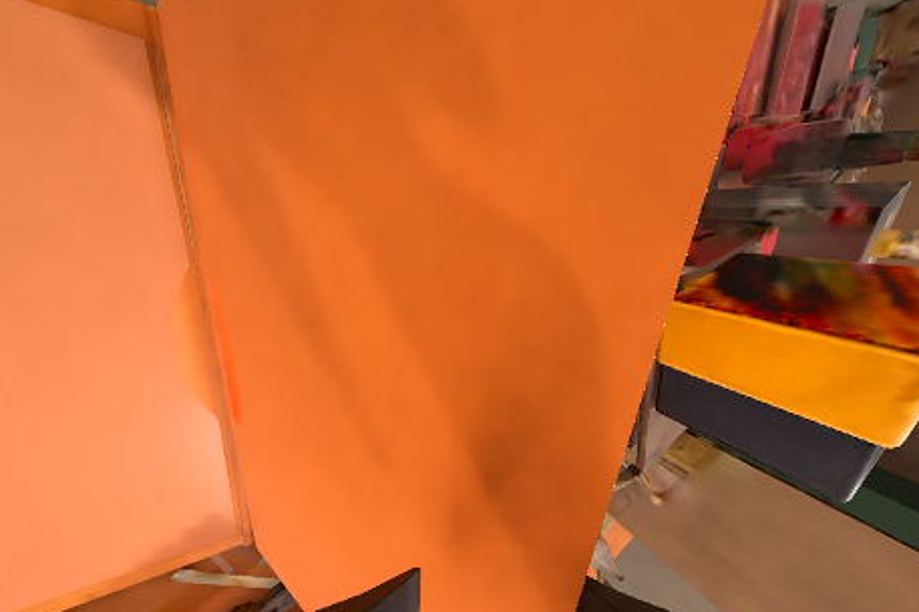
> Compute the lateral displacement of the long yellowish strip at (188,574) from the center of the fingertips. Round it.
Left: 0.24m
> Compute the lateral displacement of the spot at (250,429) from the center of the fingertips. Round it.
Left: 0.15m
> Compute the lateral displacement of the spot at (322,588) from the center of the fingertips. Round it.
Left: 0.10m
> Compute the lateral displacement of the spot at (9,596) from the center of the fingertips. Round it.
Left: 0.29m
> Do the fingers need to come up or go down in the wrist cam's view to aim at the spot at (9,596)?
Down
> What's the forward offset of the long yellowish strip at (188,574) from the fingertips along the tool axis? Round it.
0.14m
> How far should the fingers shift up or down, in the wrist frame, to be in line with the spot at (250,429)? Round it.
Up: 0.04m
